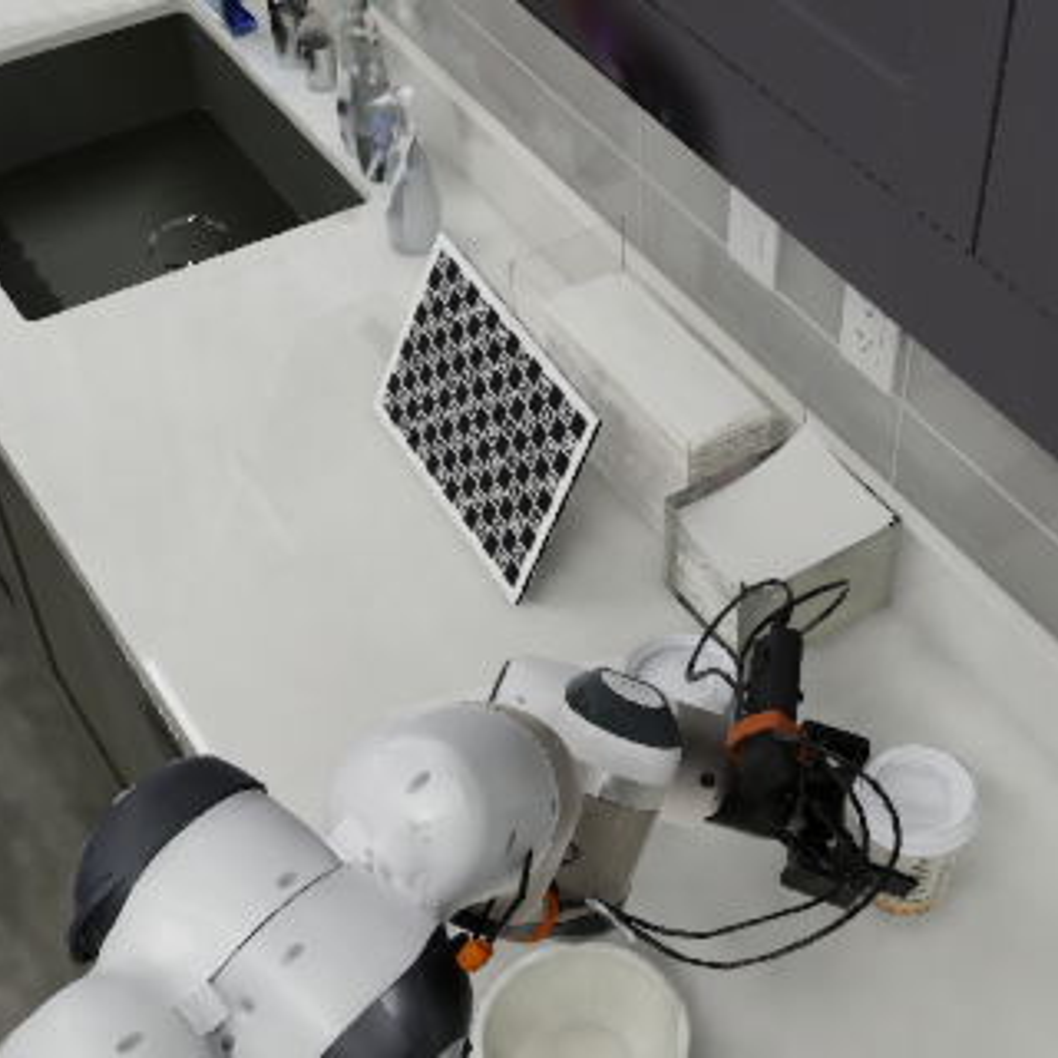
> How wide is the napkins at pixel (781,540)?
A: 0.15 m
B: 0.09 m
A: 0.15 m
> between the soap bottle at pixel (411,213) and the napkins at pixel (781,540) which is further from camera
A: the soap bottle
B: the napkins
A: the soap bottle
